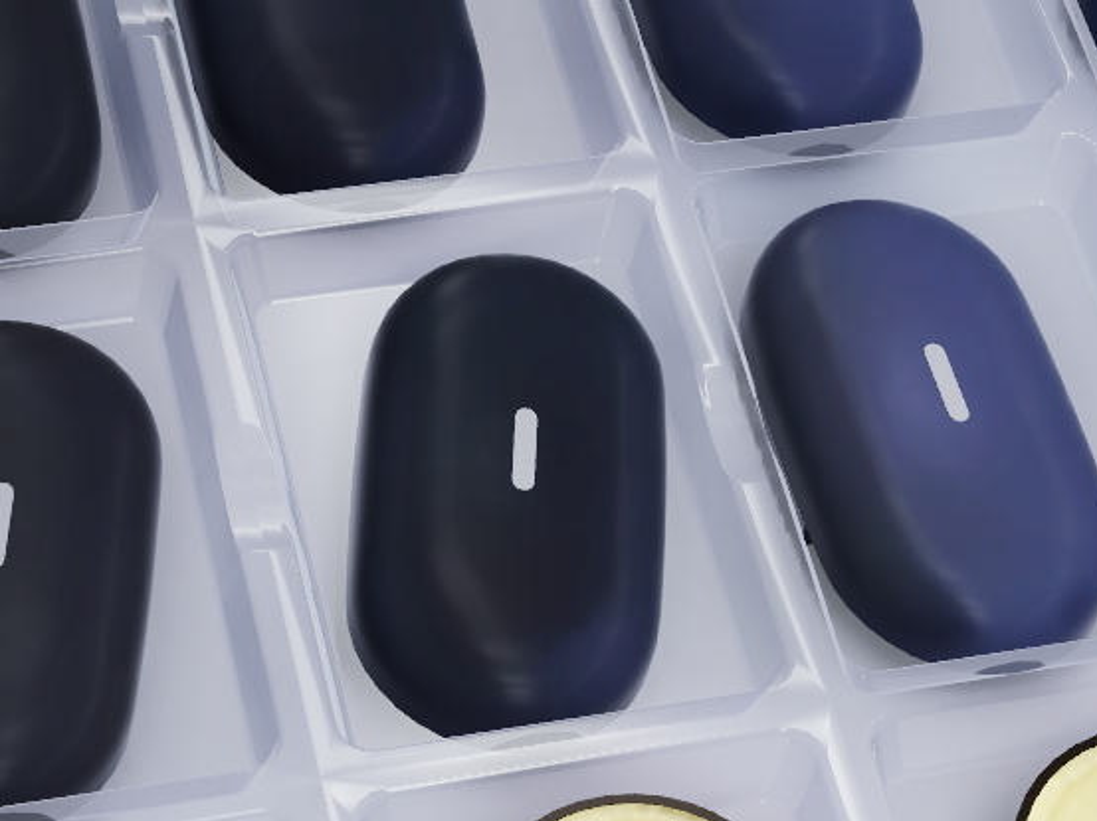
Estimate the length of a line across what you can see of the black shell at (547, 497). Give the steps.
Actual size ≈ 4.6 cm
Endpoints: (350, 491), (667, 502)
Size in pixels = √((667 − 350)² + (502 − 491)²) = 317 px
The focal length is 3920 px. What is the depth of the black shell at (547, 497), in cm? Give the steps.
Distance = focal length × actual size ÷ size in pixels = 3920 × 4.6 ÷ 317 = 56.9 cm
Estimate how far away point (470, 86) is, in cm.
61.2
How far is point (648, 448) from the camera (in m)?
0.57
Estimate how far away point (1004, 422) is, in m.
0.57
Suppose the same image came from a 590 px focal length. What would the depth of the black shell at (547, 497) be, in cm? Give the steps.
Distance = focal length × actual size ÷ size in pixels = 590 × 4.6 ÷ 317 = 8.6 cm
